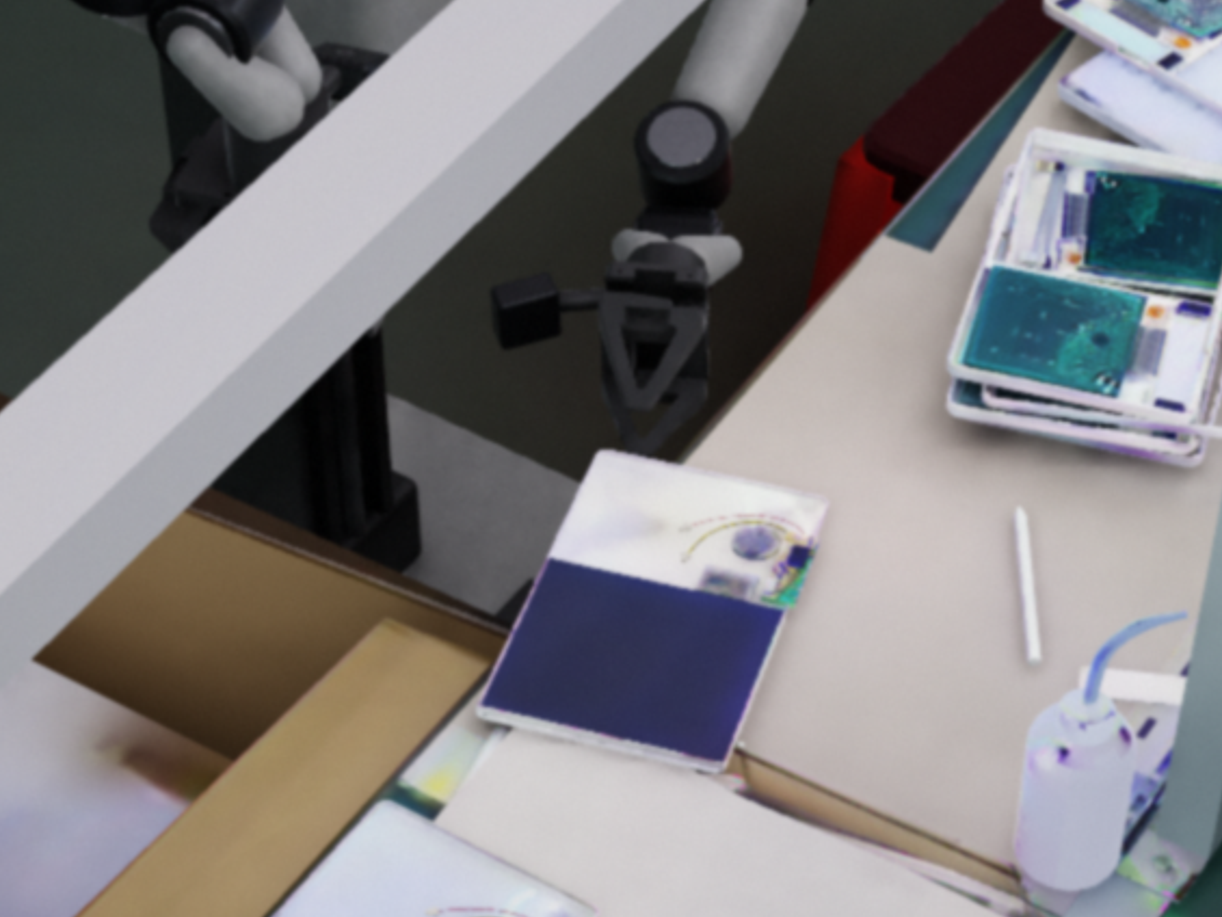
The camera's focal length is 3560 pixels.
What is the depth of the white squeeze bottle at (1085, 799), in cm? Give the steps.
True size ≈ 5.9 cm
Edges: (1021, 790), (1128, 806)
Apparent size = √((1128 - 1021)² + (806 - 790)²) = 108 px
Distance from the camera = focal length × true size / apparent size = 3560 × 5.9 / 108 = 194.5 cm
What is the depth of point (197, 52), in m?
1.800
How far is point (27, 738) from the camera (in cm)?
240.5
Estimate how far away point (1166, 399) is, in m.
2.183
